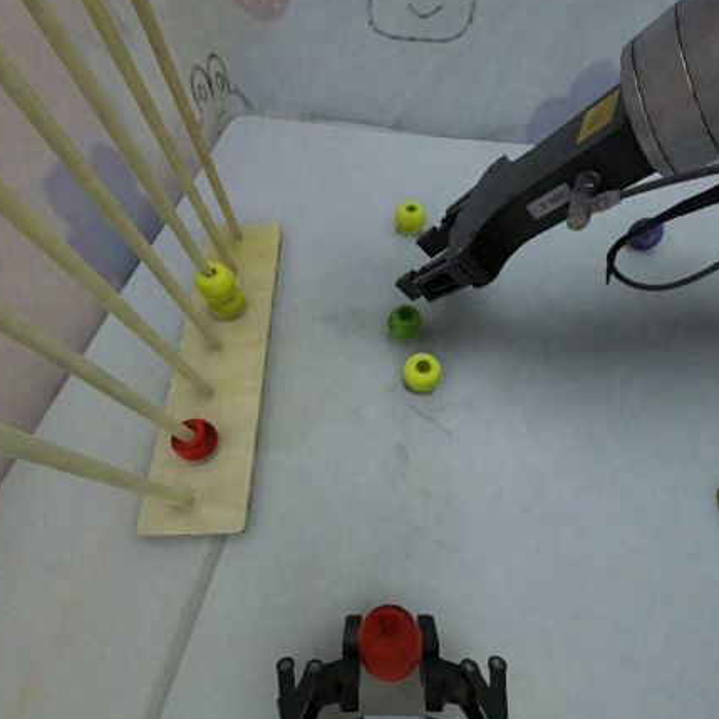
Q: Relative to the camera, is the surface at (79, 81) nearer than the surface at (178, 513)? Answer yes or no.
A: yes
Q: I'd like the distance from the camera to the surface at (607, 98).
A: 165 mm
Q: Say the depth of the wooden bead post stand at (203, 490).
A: 235 mm
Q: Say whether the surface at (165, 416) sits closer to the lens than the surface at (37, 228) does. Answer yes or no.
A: no
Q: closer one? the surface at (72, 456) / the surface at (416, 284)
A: the surface at (72, 456)
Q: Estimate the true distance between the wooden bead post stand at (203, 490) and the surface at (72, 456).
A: 106 mm
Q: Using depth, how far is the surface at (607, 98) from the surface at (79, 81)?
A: 230 mm
